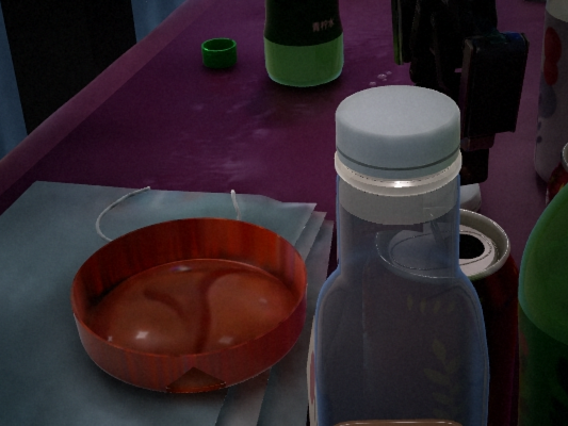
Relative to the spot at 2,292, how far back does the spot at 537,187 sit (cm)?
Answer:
11 centimeters
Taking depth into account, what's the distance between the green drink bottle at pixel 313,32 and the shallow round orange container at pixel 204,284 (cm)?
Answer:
32 centimeters
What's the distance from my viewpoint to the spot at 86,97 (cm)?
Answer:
86 centimeters
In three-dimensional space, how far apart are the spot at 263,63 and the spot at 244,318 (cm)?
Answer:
40 centimeters
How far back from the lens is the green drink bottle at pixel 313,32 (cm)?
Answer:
82 centimeters
